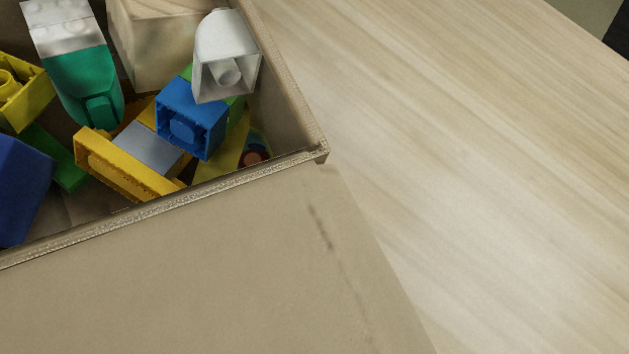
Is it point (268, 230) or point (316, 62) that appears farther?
point (316, 62)

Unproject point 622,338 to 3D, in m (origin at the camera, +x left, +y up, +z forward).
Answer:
(-0.206, -0.108, 0.316)

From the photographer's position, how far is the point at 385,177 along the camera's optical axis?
33.9 cm

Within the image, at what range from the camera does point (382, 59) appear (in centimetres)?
38.6

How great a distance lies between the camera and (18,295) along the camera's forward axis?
0.17 meters

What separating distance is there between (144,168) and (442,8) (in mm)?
292

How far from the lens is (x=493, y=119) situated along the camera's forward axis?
379mm

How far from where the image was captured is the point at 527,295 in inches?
12.49

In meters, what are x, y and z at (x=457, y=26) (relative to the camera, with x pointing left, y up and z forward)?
(-0.122, 0.128, 0.418)

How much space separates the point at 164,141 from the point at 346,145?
0.12m

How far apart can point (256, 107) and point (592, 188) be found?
26.3 cm

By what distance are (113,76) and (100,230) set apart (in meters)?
0.11

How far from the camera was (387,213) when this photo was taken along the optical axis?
1.070 feet

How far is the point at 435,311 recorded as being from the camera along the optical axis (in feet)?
0.99

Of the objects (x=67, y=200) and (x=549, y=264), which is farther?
(x=549, y=264)

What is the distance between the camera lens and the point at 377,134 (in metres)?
0.35

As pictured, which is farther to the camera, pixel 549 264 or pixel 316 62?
pixel 316 62
